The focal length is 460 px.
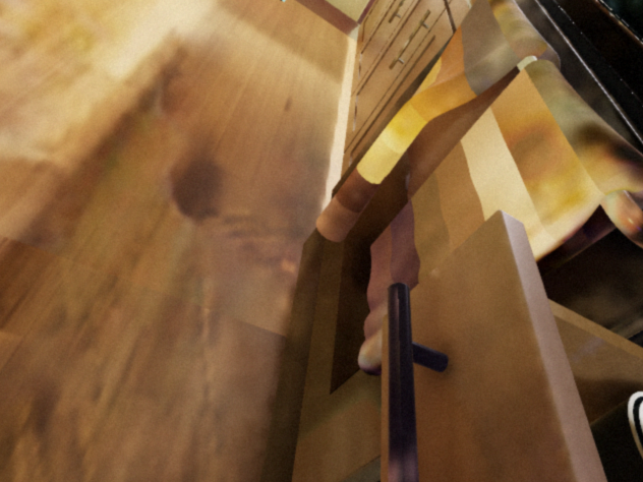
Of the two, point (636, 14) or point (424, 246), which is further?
point (636, 14)

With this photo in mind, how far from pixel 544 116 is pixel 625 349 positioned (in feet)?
0.734

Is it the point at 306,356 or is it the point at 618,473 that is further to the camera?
the point at 306,356

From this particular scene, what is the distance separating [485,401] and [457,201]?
30.3 cm

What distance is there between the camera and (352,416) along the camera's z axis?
0.588 meters

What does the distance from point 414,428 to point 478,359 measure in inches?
1.67

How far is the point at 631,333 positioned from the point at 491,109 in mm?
259

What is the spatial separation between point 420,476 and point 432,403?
3.2 cm

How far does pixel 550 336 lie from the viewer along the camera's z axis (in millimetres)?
177

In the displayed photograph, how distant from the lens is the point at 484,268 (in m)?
0.220

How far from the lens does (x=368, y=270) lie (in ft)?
2.424

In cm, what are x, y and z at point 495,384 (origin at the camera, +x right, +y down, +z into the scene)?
(7.2, 5.9, 18.0)

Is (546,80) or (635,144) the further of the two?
(546,80)

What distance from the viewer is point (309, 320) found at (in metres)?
0.984

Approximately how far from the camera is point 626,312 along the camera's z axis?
1.014 ft

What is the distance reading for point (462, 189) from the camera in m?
0.456

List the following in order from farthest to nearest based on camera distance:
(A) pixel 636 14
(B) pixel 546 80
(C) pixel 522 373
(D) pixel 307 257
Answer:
(D) pixel 307 257 → (A) pixel 636 14 → (B) pixel 546 80 → (C) pixel 522 373

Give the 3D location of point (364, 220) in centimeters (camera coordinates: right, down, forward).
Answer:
(8.4, -3.8, 86.0)

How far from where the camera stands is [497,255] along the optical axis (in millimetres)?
215

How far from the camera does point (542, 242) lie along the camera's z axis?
0.340 metres

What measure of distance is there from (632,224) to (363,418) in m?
0.386

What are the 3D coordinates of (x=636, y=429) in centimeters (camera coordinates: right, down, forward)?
(17.2, 10.4, 22.8)

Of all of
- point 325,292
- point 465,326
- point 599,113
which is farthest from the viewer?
point 325,292
